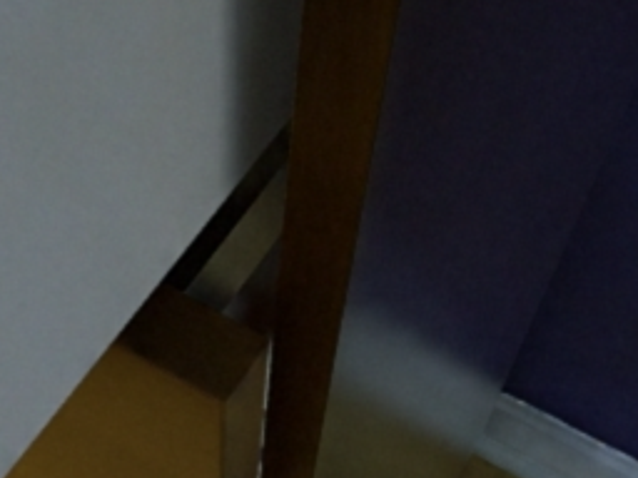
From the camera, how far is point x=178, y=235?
The camera sees point x=178, y=235 at a depth of 21.7 cm.
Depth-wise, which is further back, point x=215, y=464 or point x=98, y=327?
As for point x=215, y=464 and point x=98, y=327, the farther away is point x=215, y=464.
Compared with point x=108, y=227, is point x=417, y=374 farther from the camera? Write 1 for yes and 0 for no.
1
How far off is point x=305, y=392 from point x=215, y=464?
The distance separating point x=215, y=464 and point x=305, y=392 is roughly 3.0 cm.
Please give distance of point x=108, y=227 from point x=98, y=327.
distance from point x=108, y=227 to point x=98, y=327 is roughly 2.3 cm
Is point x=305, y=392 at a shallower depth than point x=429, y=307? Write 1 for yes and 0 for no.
1
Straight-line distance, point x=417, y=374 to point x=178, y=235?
The straight-line distance between point x=417, y=374 and point x=178, y=235 is 20.0 cm.
